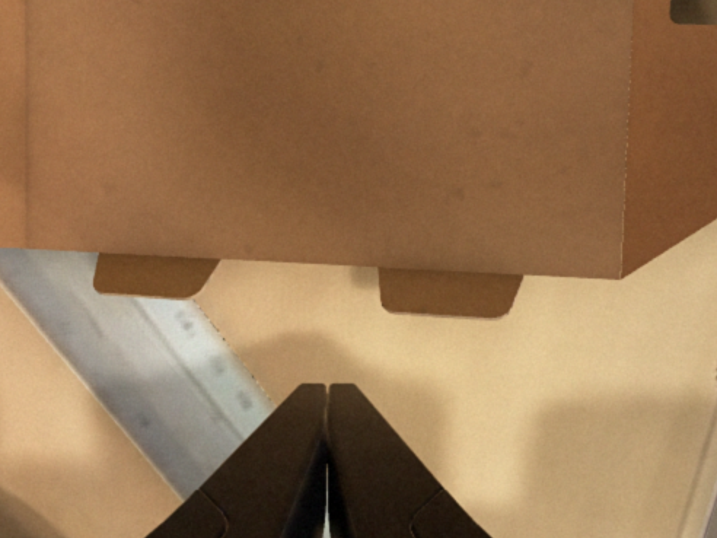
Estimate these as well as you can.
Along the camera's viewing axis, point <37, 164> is 14.7 cm out.
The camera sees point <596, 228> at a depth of 12.7 cm.
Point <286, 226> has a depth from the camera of 13.8 cm.
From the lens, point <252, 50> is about 13.7 cm away.
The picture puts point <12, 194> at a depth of 14.8 cm.
